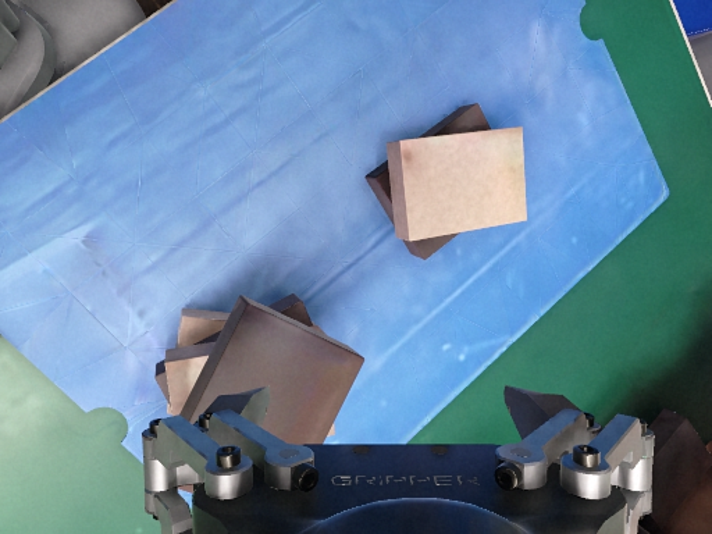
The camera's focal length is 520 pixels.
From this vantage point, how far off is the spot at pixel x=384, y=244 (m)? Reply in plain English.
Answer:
Seen from the camera, the spot at pixel x=384, y=244 lies at a depth of 0.401 meters.
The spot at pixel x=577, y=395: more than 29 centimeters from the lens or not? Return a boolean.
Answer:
True
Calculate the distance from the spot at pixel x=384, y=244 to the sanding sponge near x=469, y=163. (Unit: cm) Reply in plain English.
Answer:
Between the spot at pixel x=384, y=244 and the sanding sponge near x=469, y=163, the distance is 8.8 centimeters.
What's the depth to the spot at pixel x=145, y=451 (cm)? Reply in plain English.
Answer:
The range from the camera to the spot at pixel x=145, y=451 is 14.5 centimeters.
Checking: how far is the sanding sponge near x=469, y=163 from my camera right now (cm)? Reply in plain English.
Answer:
Along the camera's viewing axis, the sanding sponge near x=469, y=163 is 35.9 centimeters out.
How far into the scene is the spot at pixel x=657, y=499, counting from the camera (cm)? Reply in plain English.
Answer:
In this image, the depth of the spot at pixel x=657, y=499 is roughly 51.8 centimeters.
